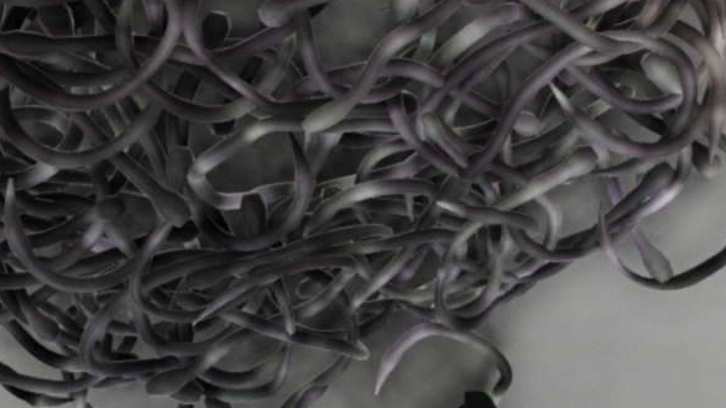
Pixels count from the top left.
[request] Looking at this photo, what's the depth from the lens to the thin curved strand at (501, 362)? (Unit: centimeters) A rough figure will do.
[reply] 11cm.
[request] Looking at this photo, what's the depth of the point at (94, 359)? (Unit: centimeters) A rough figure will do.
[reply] 9cm.
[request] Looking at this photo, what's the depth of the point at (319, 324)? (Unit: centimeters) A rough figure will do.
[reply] 11cm.
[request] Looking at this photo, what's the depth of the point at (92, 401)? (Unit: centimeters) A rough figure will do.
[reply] 12cm.
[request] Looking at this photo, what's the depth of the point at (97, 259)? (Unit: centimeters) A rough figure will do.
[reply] 9cm.
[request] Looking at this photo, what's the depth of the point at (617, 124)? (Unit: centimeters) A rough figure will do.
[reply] 9cm.
